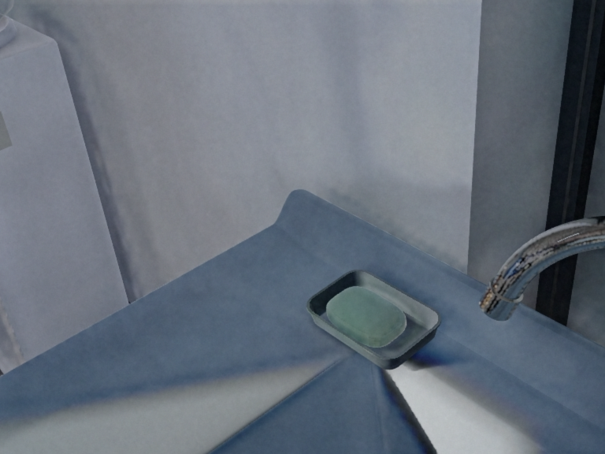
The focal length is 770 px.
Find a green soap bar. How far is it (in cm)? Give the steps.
Pixel: (377, 325)
Endpoints: (335, 295), (397, 337)
Size in pixels = sqrt((397 - 335)**2 + (337 - 295)**2) = 75 px
True size ~ 8.2 cm
Depth = focal length * true size / size in pixels = 770 * 8.2 / 75 = 84.2 cm
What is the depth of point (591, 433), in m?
0.679
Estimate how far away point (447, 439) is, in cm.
74.4
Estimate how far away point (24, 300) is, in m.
1.628
